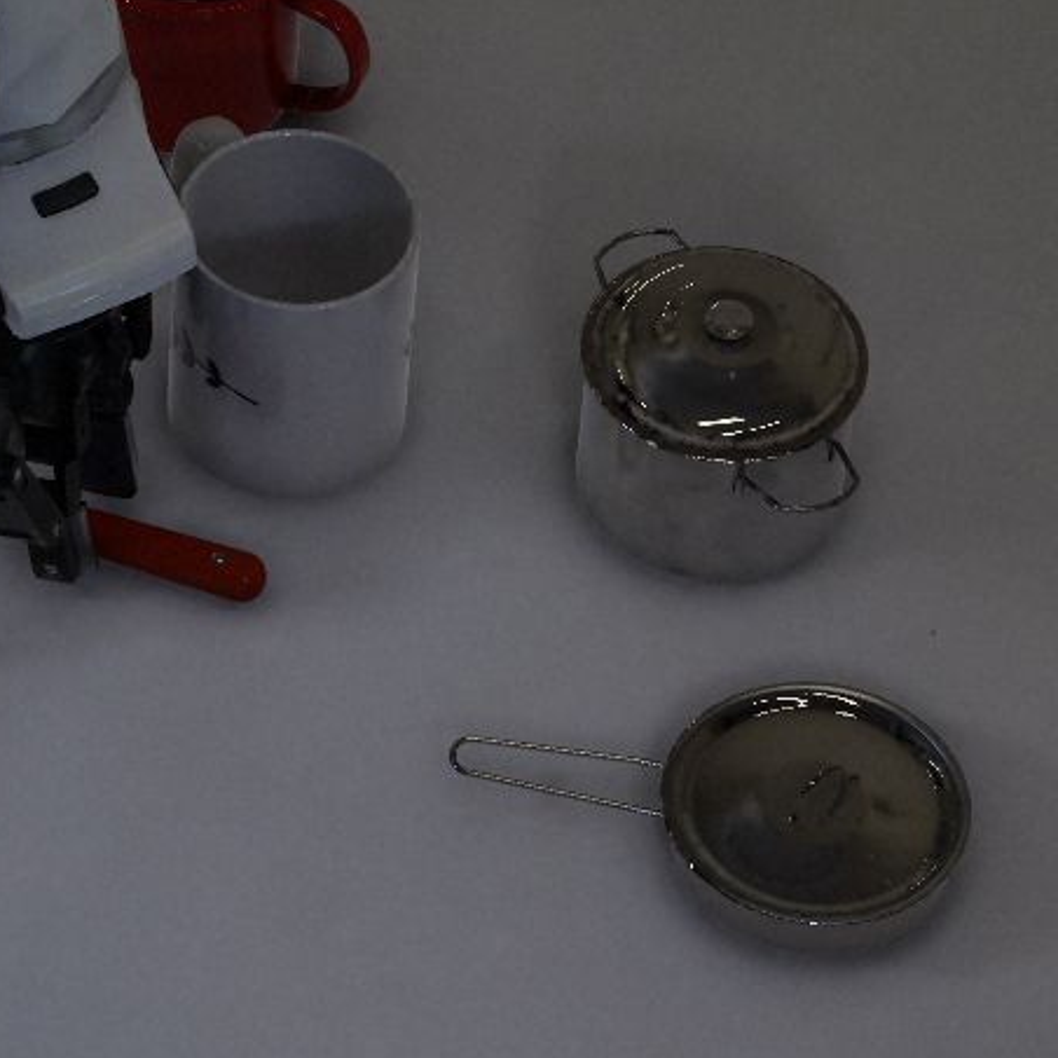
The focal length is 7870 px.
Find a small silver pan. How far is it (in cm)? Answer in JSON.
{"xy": [799, 937], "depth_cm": 252.2}
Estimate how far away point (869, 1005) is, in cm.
252.2
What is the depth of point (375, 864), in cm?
255.9
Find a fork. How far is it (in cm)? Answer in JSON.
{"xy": [136, 551], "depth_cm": 263.1}
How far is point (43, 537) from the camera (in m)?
2.571
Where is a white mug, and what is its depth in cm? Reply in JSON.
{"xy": [331, 401], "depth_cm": 262.6}
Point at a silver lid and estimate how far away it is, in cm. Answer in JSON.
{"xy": [717, 389], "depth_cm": 258.9}
